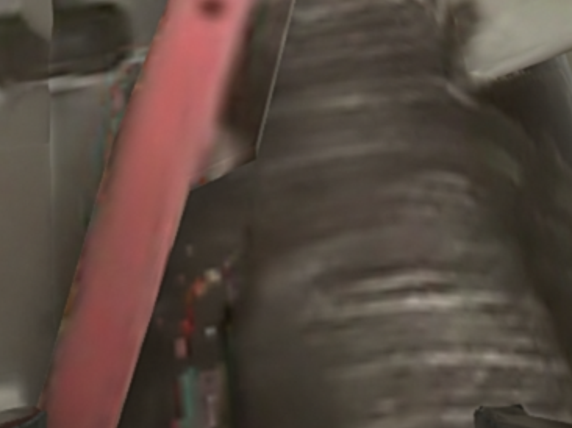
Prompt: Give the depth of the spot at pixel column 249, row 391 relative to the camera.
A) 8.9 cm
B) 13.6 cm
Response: B

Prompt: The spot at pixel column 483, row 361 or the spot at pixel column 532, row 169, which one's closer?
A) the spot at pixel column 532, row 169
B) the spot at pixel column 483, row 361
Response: B

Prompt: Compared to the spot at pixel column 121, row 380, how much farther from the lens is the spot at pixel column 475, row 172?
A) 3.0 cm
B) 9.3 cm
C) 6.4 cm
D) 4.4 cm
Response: A

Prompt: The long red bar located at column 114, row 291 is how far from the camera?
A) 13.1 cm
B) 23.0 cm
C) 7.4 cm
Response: A

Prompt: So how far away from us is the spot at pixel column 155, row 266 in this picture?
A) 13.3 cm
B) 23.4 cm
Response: A

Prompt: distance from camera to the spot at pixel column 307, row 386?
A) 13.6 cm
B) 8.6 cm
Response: A

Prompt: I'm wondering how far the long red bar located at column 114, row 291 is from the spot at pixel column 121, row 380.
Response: 1.2 cm.

